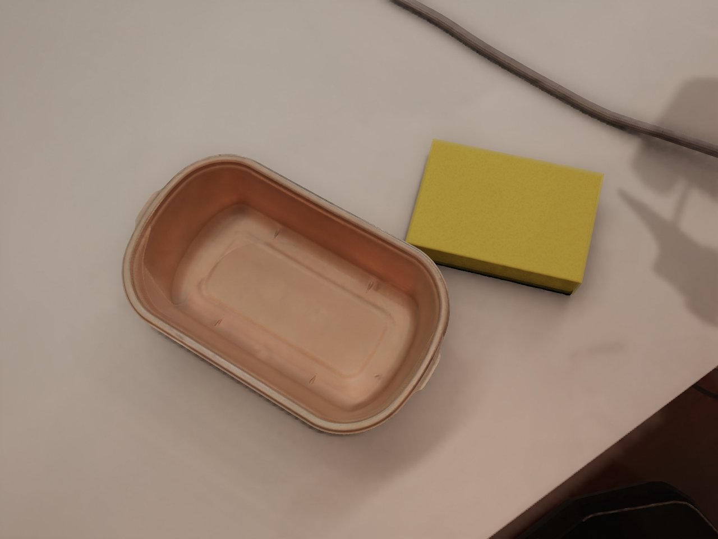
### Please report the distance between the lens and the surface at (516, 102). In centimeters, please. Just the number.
50.3

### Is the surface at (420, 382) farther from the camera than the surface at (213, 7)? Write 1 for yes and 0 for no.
0

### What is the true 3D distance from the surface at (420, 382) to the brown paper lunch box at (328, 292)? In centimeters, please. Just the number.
9.5

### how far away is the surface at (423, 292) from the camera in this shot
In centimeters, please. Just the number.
44.2

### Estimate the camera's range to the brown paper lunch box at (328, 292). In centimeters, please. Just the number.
47.3

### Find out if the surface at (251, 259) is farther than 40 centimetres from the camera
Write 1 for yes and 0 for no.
1

